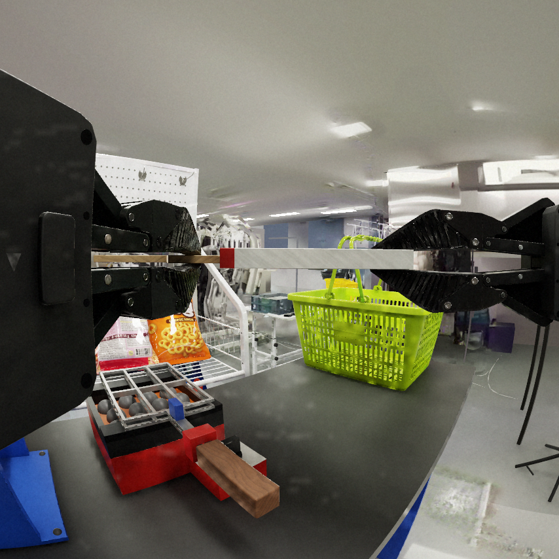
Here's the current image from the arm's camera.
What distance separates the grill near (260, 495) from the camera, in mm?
161
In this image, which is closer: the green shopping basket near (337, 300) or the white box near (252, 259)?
white box
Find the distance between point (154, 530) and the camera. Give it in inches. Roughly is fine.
8
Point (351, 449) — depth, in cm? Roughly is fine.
36
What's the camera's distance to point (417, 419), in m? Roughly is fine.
0.42
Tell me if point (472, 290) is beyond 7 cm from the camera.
yes
